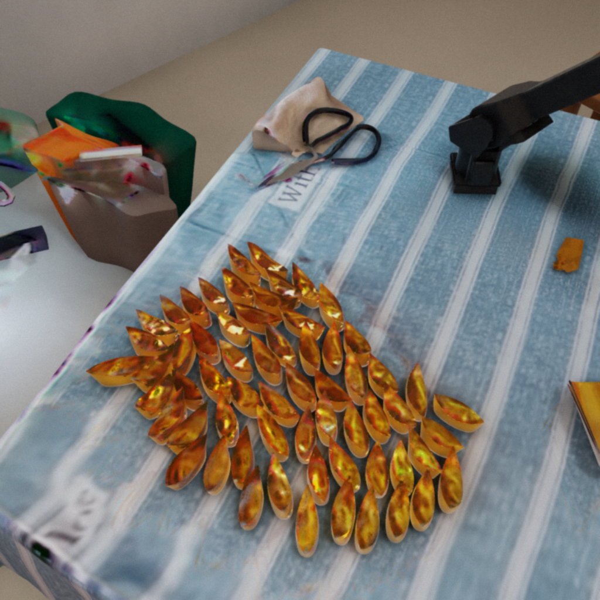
Under 40 in from the camera, the point at (558, 487)? Return a boolean.
True
What's the camera depth reading for the amber teardrop-shaped shell located at (345, 507)?
25.2 in.
Between the point at (124, 538) and the point at (351, 112), what's closest to the camera?
The point at (124, 538).
